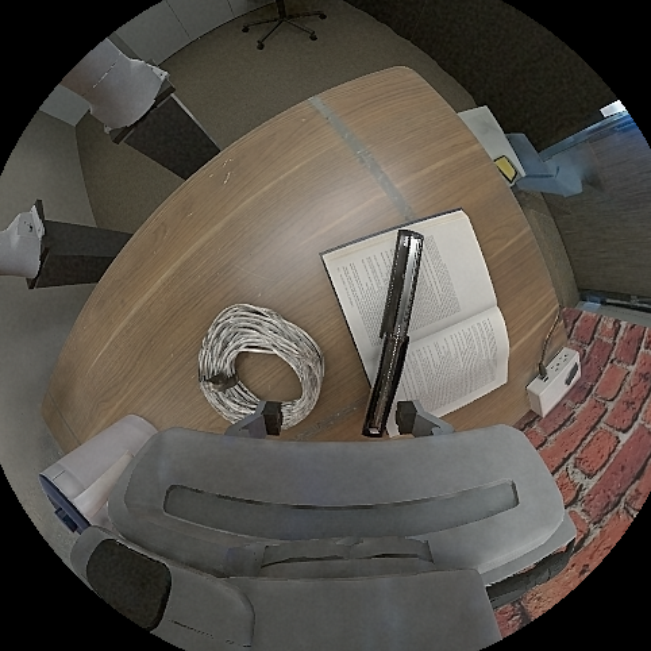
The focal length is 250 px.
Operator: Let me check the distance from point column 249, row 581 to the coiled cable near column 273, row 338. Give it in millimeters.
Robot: around 290 millimetres
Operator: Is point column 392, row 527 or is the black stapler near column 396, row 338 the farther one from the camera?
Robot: the black stapler near column 396, row 338
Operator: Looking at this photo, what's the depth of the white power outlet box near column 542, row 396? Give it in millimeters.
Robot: around 330 millimetres
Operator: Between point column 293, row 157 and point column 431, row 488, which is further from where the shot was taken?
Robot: point column 293, row 157
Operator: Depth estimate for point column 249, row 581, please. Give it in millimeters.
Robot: around 34 millimetres
